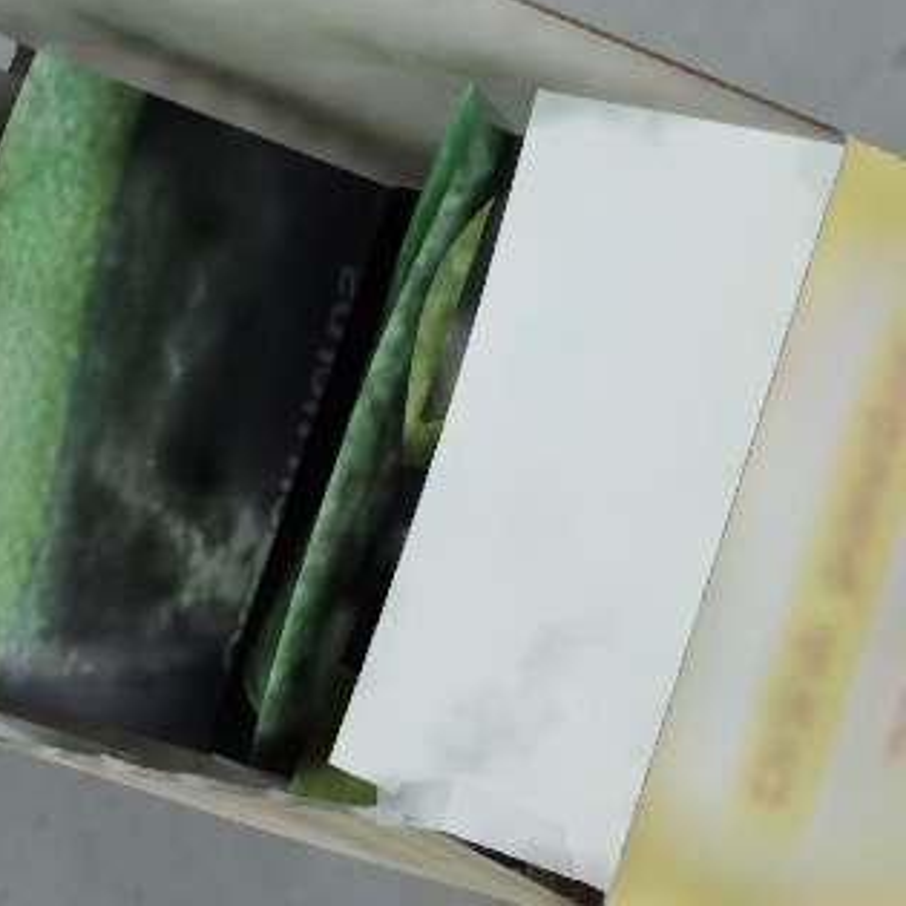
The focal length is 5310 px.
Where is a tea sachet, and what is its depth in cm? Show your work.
Location: (122, 473)
Endpoints: (23, 701), (209, 117)
Span in the image = √((209 − 23)² + (701 − 117)²) = 613 px
Physical span ≈ 6.2 cm
Distance = focal length × physical span ÷ span in the image = 5310 × 6.2 ÷ 613 = 53.7 cm
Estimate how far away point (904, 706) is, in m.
0.453
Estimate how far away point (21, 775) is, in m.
0.711
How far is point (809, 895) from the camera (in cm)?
44.9
